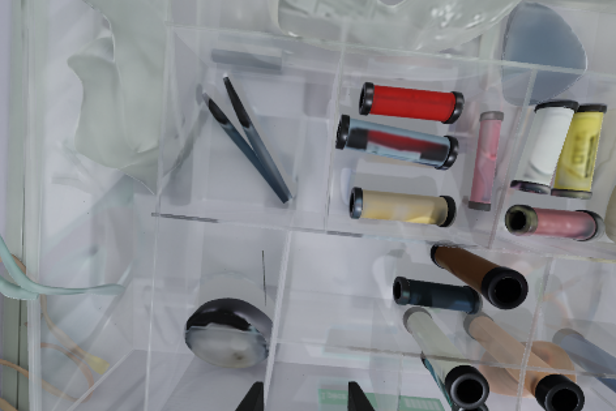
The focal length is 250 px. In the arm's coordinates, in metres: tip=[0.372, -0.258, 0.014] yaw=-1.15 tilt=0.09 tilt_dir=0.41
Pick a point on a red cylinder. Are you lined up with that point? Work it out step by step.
Red cylinder: pixel (410, 102)
Spot straight below the gripper: (308, 295)
Offset right in the picture ≈ 0.059 m
Offset up in the picture ≈ 0.122 m
Picture right, in the arm's axes = (cos(yaw), sin(yaw)) = (cos(-1.15), sin(-1.15)) = (0.408, -0.913)
Picture up, in the arm's axes = (-sin(yaw), cos(yaw)) = (0.913, 0.408)
Move = offset right · picture right + offset up · picture up = 0.059 · (0.408, -0.913) + 0.122 · (0.913, 0.408) = (0.135, -0.004) m
Goal = tip + move = (0.372, -0.258) + (0.135, -0.004) = (0.507, -0.262) m
Length of the move = √(0.135² + (-0.004)²) = 0.135 m
Lined up (within 0.02 m)? 0.135 ≥ 0.02, so no
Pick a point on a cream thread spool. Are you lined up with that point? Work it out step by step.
Cream thread spool: pixel (452, 376)
Spot straight below the gripper: (308, 295)
Offset right in the picture ≈ 0.067 m
Offset up in the picture ≈ -0.011 m
Picture right, in the arm's axes = (cos(yaw), sin(yaw)) = (cos(-1.15), sin(-1.15)) = (0.408, -0.913)
Picture up, in the arm's axes = (-sin(yaw), cos(yaw)) = (0.913, 0.408)
Move = offset right · picture right + offset up · picture up = 0.067 · (0.408, -0.913) + (-0.011) · (0.913, 0.408) = (0.017, -0.066) m
Goal = tip + move = (0.372, -0.258) + (0.017, -0.066) = (0.389, -0.324) m
Length of the move = √(0.017² + (-0.066)²) = 0.068 m
Lined up (within 0.02 m)? 0.068 ≥ 0.02, so no
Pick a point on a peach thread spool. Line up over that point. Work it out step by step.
Peach thread spool: pixel (569, 401)
Spot straight below the gripper: (308, 295)
Offset right in the picture ≈ 0.120 m
Offset up in the picture ≈ -0.022 m
Picture right, in the arm's axes = (cos(yaw), sin(yaw)) = (cos(-1.15), sin(-1.15)) = (0.408, -0.913)
Picture up, in the arm's axes = (-sin(yaw), cos(yaw)) = (0.913, 0.408)
Move = offset right · picture right + offset up · picture up = 0.120 · (0.408, -0.913) + (-0.022) · (0.913, 0.408) = (0.029, -0.119) m
Goal = tip + move = (0.372, -0.258) + (0.029, -0.119) = (0.401, -0.377) m
Length of the move = √(0.029² + (-0.119)²) = 0.122 m
Lined up before the move (within 0.02 m)? 0.122 ≥ 0.02, so no
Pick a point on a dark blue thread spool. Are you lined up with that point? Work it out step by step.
Dark blue thread spool: pixel (435, 295)
Spot straight below the gripper: (308, 295)
Offset right in the picture ≈ 0.077 m
Offset up in the picture ≈ 0.008 m
Picture right, in the arm's axes = (cos(yaw), sin(yaw)) = (cos(-1.15), sin(-1.15)) = (0.408, -0.913)
Picture up, in the arm's axes = (-sin(yaw), cos(yaw)) = (0.913, 0.408)
Move = offset right · picture right + offset up · picture up = 0.077 · (0.408, -0.913) + 0.008 · (0.913, 0.408) = (0.039, -0.067) m
Goal = tip + move = (0.372, -0.258) + (0.039, -0.067) = (0.411, -0.325) m
Length of the move = √(0.039² + (-0.067)²) = 0.078 m
Lined up (within 0.02 m)? 0.078 ≥ 0.02, so no
